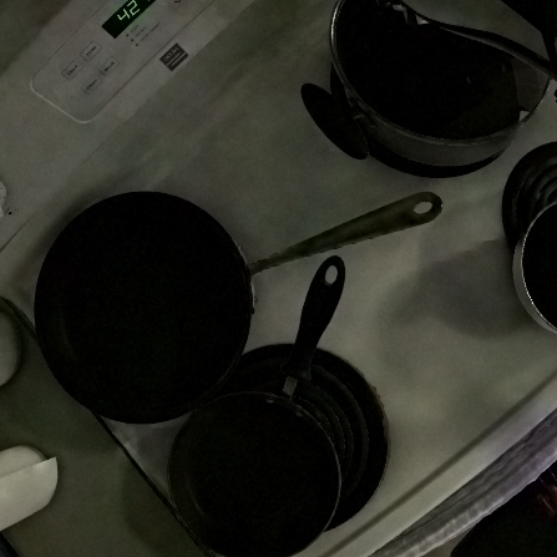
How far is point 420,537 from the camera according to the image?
0.69 meters

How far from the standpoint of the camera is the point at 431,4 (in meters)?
0.25

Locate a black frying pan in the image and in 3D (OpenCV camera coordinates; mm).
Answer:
[233,491], at (-51, 254, 670)

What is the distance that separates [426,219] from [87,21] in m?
0.36

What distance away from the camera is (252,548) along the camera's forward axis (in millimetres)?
645

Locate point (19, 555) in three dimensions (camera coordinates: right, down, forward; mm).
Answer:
(-374, 393, 724)

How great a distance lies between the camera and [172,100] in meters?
0.67

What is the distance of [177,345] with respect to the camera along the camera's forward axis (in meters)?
0.70

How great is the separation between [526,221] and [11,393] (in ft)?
2.30

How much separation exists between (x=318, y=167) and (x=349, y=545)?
45.2cm

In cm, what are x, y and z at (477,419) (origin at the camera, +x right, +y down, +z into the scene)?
(23.5, 15.3, 64.6)

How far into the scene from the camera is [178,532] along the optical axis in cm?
68.8

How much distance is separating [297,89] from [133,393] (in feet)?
1.41

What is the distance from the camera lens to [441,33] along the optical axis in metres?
0.52

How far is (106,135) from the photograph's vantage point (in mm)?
599

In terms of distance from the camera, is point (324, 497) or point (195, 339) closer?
point (324, 497)
